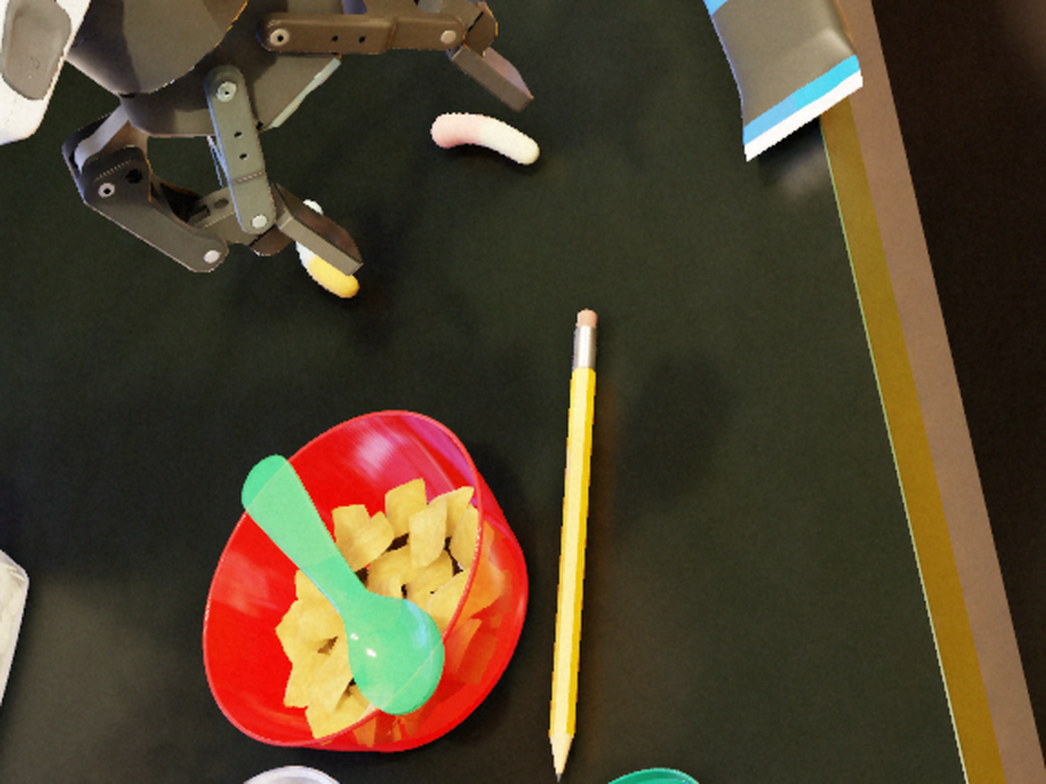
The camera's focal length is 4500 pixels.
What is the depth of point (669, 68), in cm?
159.0
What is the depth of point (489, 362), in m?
1.58
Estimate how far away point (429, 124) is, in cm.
166.4
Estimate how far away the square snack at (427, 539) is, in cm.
157.9
